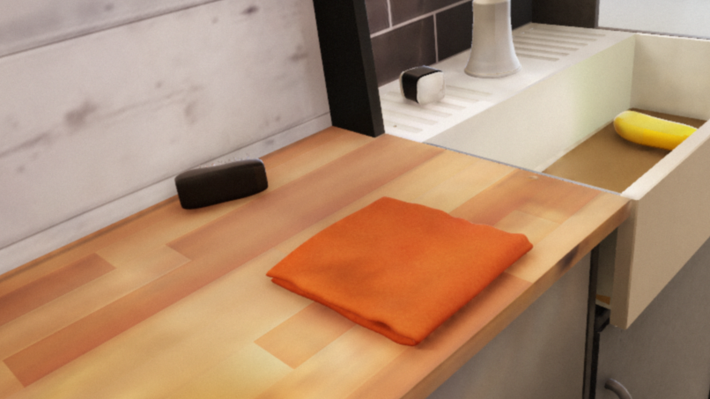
### When you look at this photo, can you tell me which of the two, the small dark brush located at <226, 186> or point <473, 284>, is positioned farther away from the camera that took it? Return JSON.
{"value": "small dark brush located at <226, 186>"}

### Estimate the distance between the camera and point <22, 75>. Answer in millimeters. Return JSON.
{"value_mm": 383}

### What's the distance to the folded orange cloth located at <342, 267> from the camera position? Answer in millimeters. Return JSON.
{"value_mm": 349}

### At what distance from the camera does point <491, 346> appear? Answer in millimeters. Return JSON.
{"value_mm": 357}

### I'd like to know the distance between the small dark brush located at <226, 186> and the folded orange cloth located at <342, 267>. Answer in millimeters. Return JSON.
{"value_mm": 132}

### If I'm looking through this camera, how far away is point <566, 209>? Answer in millimeters. Return JSON.
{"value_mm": 394}

